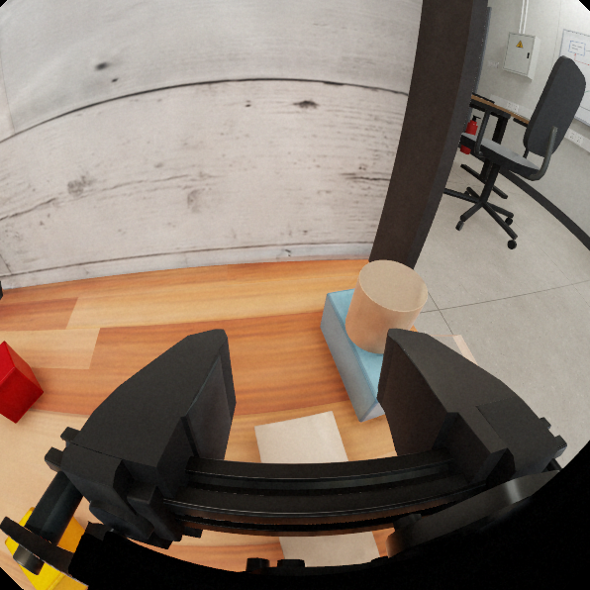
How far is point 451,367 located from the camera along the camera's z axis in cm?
5.1

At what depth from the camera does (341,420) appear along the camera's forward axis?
123mm

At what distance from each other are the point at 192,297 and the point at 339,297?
0.09 m

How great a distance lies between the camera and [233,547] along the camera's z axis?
7.8 centimetres

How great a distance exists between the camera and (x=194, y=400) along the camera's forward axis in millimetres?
42

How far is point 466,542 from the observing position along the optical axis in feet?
0.03

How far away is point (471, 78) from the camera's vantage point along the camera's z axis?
0.255ft

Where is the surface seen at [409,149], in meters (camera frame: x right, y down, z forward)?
(0.063, -0.080, 0.131)

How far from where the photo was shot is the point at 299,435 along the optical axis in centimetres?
9.1

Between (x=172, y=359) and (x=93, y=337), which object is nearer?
(x=172, y=359)

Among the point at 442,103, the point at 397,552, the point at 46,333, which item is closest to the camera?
the point at 397,552

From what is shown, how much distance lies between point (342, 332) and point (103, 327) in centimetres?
14.4

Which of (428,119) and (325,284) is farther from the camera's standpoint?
(325,284)

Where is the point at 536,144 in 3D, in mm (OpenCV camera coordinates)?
(1165, -713, 844)

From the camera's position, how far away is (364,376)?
11.0cm

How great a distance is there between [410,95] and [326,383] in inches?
6.37

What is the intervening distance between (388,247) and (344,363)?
0.09 metres
